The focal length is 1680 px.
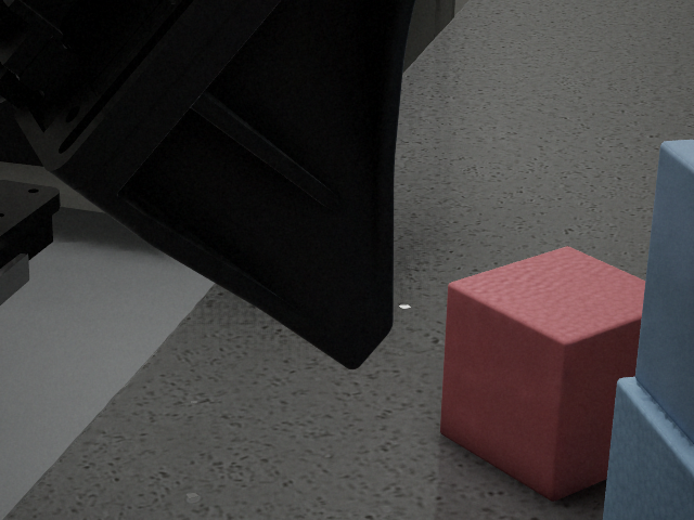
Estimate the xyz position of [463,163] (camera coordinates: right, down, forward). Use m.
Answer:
(0.056, -0.047, 0.808)

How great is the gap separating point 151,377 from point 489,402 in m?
0.129

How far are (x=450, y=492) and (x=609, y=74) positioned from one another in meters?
0.473

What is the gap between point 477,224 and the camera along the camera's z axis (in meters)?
0.736

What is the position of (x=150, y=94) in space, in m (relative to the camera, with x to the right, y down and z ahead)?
(-0.031, -0.026, 0.266)

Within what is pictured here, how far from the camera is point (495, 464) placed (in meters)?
0.542

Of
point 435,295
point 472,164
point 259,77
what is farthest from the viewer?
point 472,164

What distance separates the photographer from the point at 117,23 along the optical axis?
0.288 m

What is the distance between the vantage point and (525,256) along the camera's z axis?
0.705 meters

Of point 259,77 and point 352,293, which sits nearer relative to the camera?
point 259,77

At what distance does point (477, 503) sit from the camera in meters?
0.523

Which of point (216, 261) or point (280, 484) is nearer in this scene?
point (216, 261)

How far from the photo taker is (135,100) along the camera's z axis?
266mm

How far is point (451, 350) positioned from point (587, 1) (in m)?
0.601

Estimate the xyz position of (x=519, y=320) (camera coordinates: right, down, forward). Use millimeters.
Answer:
(53, 19, 517)

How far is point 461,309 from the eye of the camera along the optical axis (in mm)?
538

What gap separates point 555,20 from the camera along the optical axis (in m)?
1.055

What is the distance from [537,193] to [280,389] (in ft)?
0.749

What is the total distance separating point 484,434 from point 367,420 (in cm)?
4.6

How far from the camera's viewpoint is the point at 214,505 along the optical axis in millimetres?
518

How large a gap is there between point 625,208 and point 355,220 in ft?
1.520

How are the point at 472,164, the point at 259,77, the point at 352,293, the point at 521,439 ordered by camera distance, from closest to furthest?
1. the point at 259,77
2. the point at 352,293
3. the point at 521,439
4. the point at 472,164

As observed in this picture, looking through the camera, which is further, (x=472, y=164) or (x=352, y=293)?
(x=472, y=164)
